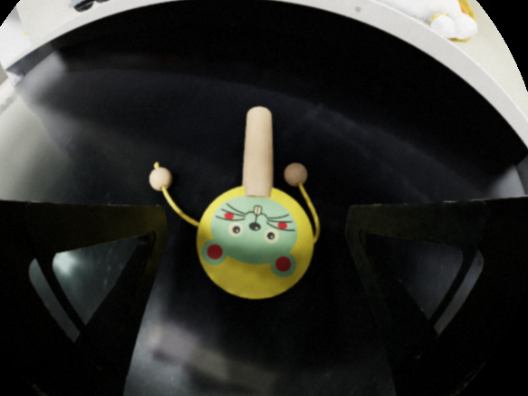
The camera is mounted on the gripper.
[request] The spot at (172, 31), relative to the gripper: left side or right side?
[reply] left
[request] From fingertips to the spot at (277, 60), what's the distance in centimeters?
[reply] 18.4
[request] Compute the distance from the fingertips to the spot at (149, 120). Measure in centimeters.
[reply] 11.5
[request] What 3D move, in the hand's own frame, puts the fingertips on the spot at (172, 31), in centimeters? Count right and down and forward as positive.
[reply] (-13.3, -21.8, 25.0)
